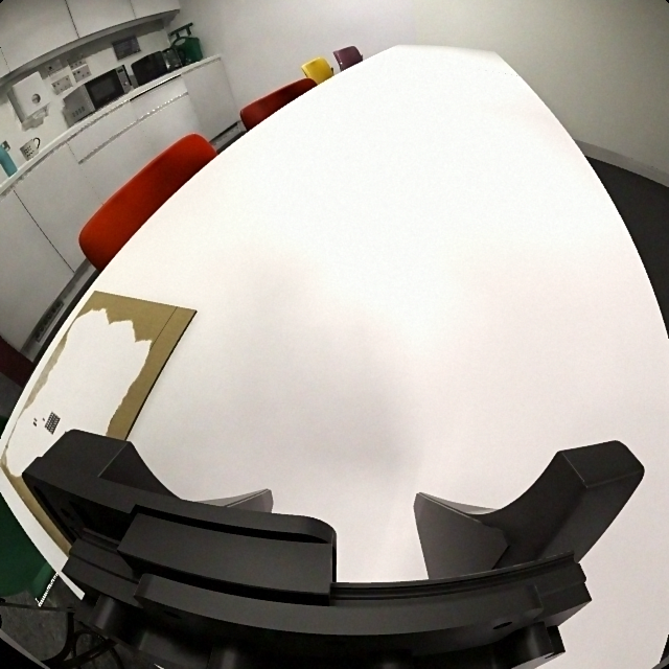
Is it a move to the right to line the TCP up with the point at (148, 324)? no
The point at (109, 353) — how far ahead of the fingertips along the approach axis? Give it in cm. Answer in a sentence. Looking down the gripper's axis, the fingertips are behind the point at (109, 353) by 16 cm.
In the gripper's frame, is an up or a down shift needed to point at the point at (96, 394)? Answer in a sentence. To aim directly at the point at (96, 394), the end effector must shift, in its own frame, down.
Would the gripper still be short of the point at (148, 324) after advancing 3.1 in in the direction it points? yes
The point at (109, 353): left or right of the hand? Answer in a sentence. Horizontally, the point at (109, 353) is offset from the gripper to the left.
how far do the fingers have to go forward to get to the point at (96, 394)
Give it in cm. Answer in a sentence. The point at (96, 394) lies ahead of the gripper tips, along the gripper axis, by 11 cm.
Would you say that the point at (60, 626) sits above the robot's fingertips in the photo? No.
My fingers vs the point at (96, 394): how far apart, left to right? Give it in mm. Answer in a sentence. I need to move sideways to line up with the point at (96, 394), and the move is 259 mm to the left.
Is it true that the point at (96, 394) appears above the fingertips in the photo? Yes.
